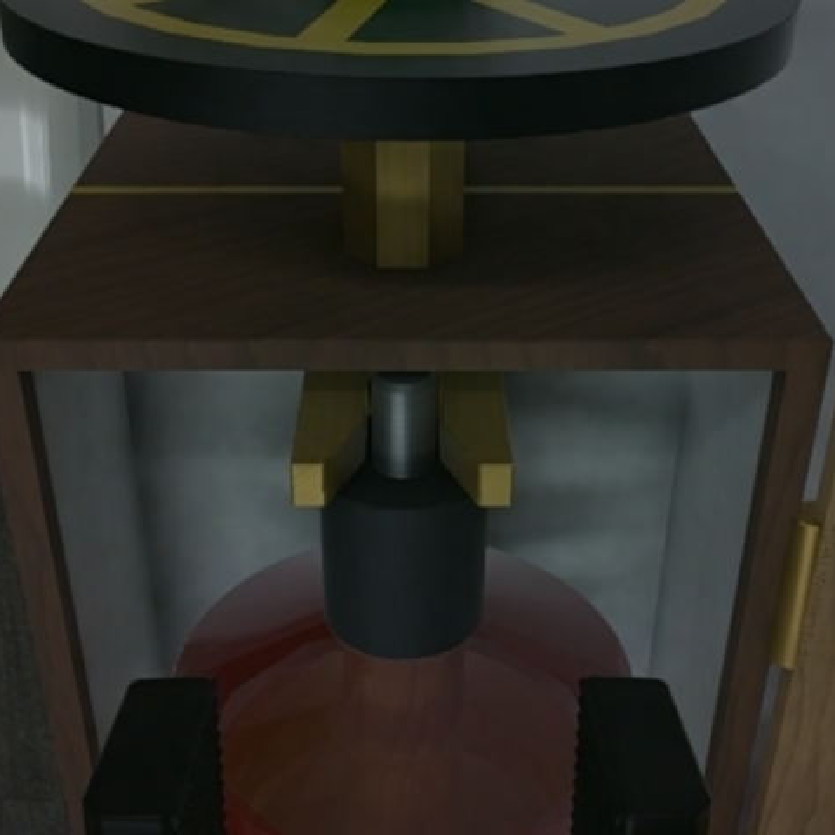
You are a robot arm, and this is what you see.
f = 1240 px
[request] Tell me the up/down offset of pixel (282,202) relative to the end effector's line of sight in the wrist image. I need it in cm.
[reply] Up by 3.6 cm.
[request] To center the gripper on pixel (282,202), go left or right?
[reply] Left.
[request] Looking down from my wrist, is pixel (818,693) off to my left?
[reply] No.
